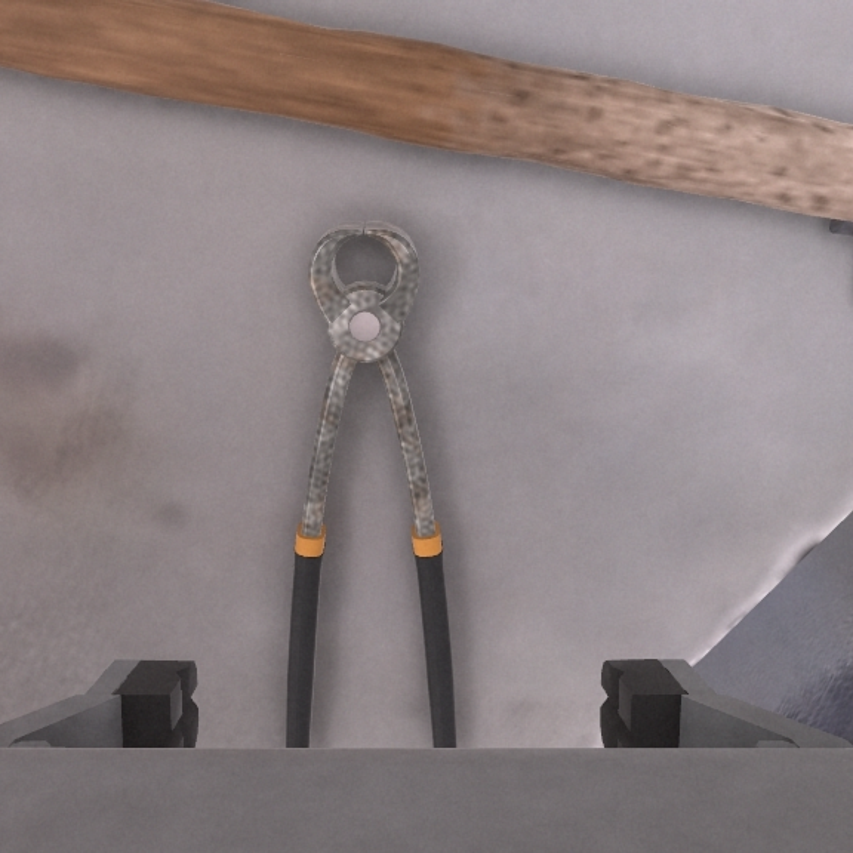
Input: Please say whether the brown wooden pole located at 54,42 lies to the right of the robot's hand.
Output: No
Input: Measure the sideways offset of the spot at pixel 282,25 from the jaws. Answer in millimetres.
Output: Just about 29 mm to the left.
Input: Find how much the brown wooden pole located at 54,42 is above or below the end effector axis, per the wrist camera. Answer in millimetres.
Output: About 141 mm up.
Input: Distance, please: fingertips to the spot at pixel 54,5. Answer in millimetres.
Output: Distance is 180 mm.
Input: What distance is the spot at pixel 487,138 from the robot's fingertips in millimetres?
Output: Distance is 139 mm.
Input: I'd like the distance from the camera to the brown wooden pole located at 54,42. Answer in millimetres.
Output: 187 mm from the camera.
